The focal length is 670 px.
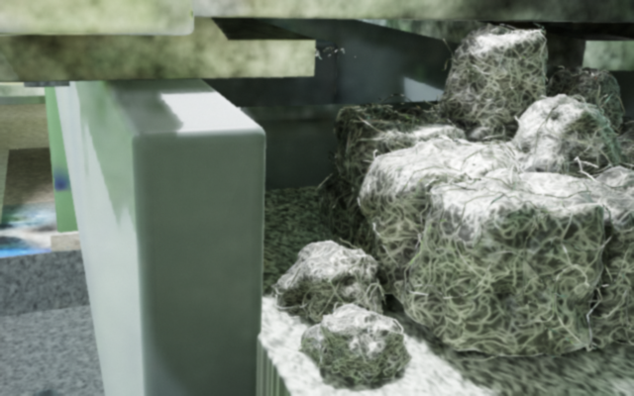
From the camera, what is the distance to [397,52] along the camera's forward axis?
0.689 meters

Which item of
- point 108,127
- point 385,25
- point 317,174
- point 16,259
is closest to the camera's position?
point 108,127

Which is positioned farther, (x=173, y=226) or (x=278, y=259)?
(x=278, y=259)

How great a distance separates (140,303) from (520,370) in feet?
0.448

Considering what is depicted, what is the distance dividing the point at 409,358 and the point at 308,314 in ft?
0.149

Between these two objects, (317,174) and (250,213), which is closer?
(250,213)

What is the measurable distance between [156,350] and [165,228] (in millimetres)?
47

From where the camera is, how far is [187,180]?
0.223m

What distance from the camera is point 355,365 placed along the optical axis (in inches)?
8.90

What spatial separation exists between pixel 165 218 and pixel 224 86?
576mm

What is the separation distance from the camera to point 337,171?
343 millimetres

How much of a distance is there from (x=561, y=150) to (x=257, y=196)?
0.136 metres

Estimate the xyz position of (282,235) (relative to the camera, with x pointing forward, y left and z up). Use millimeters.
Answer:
(345, 18, -19)

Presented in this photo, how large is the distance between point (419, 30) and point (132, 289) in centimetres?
37.1

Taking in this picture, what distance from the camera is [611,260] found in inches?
9.70

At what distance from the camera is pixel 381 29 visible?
2.349 feet

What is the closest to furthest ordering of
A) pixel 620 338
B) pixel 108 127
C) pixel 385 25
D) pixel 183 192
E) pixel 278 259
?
pixel 183 192, pixel 620 338, pixel 108 127, pixel 278 259, pixel 385 25

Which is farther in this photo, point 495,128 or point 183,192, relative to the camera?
point 495,128

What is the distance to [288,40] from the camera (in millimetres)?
315

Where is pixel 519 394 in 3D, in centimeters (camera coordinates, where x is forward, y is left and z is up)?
(22.5, -6.8, -6.6)

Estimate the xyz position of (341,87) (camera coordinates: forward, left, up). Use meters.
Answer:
(0.827, -0.030, 0.136)

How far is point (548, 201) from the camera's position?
0.246m

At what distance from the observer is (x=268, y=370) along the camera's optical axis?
24.2cm
